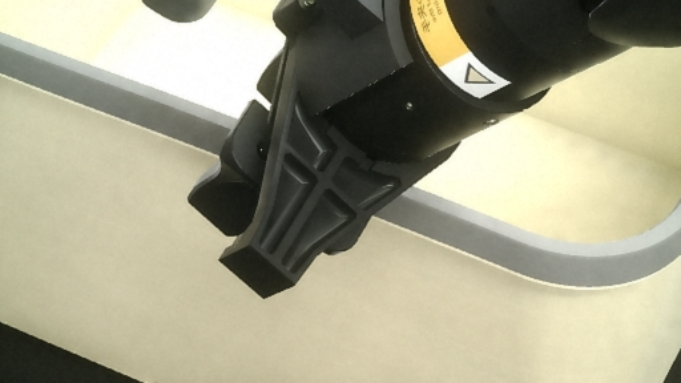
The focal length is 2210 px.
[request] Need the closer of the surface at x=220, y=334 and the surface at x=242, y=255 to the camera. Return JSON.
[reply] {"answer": "surface at x=242, y=255"}
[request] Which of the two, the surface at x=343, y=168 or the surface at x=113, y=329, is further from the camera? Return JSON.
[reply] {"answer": "surface at x=113, y=329"}
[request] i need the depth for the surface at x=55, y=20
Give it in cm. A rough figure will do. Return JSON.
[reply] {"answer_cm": 103}
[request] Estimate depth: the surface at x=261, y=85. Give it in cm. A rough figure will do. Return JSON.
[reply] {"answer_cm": 78}
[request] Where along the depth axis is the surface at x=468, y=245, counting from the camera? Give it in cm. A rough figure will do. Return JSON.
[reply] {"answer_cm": 75}
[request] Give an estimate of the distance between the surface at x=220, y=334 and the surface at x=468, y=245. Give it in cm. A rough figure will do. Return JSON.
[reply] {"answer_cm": 17}
